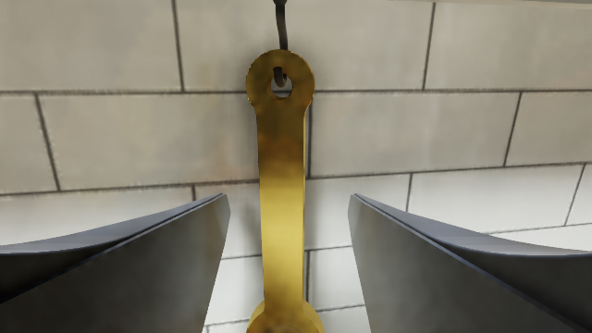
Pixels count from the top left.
How long would a straight line from the yellow spoon at (279, 209) to the spot at pixel (174, 100) be? Answer in metres.
approximately 0.057m
The yellow spoon at (279, 209) vs the spot at pixel (341, 214), which is nearer the lens?
the yellow spoon at (279, 209)
How far off is the spot at pixel (491, 309) from whoever took this picture? Answer in metres.
approximately 0.036m
Please identify which of the spot at pixel (390, 229) and the spot at pixel (265, 130) is nearest the camera.
the spot at pixel (390, 229)
Depth of the spot at pixel (174, 100) from the viewer? Answer in metres.
approximately 0.115m
How much distance separates the camera from the spot at pixel (341, 3)? Answer in metres.
approximately 0.114m
Please tell me the depth of the spot at pixel (261, 200) as seen from the camera. Answer in metres.
approximately 0.109m
